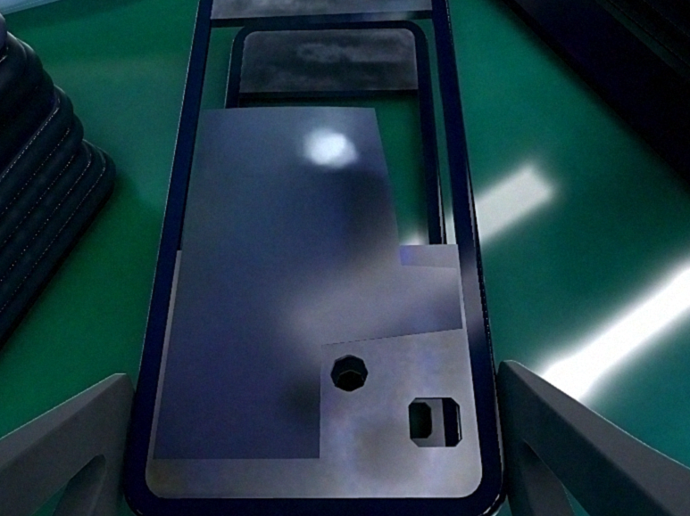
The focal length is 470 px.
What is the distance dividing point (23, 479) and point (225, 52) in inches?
6.23

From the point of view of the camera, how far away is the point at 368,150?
0.112m

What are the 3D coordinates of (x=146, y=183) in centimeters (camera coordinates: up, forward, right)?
(2.5, 15.7, -6.6)

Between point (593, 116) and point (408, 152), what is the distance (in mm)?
66

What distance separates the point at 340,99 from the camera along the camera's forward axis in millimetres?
169

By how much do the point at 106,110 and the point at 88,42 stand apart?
0.116ft

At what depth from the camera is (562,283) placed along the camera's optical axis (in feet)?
0.460

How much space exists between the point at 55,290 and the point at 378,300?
0.105 meters

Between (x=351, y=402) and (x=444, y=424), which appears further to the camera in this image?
(x=444, y=424)

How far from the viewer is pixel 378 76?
0.165 metres

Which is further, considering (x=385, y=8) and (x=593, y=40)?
(x=593, y=40)

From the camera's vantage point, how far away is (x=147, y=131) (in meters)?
0.165

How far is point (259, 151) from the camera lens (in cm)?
11.4

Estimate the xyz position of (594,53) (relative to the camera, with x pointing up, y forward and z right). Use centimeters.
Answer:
(7.0, 16.2, 8.6)

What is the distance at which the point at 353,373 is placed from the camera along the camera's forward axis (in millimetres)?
131

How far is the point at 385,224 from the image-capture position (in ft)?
0.343
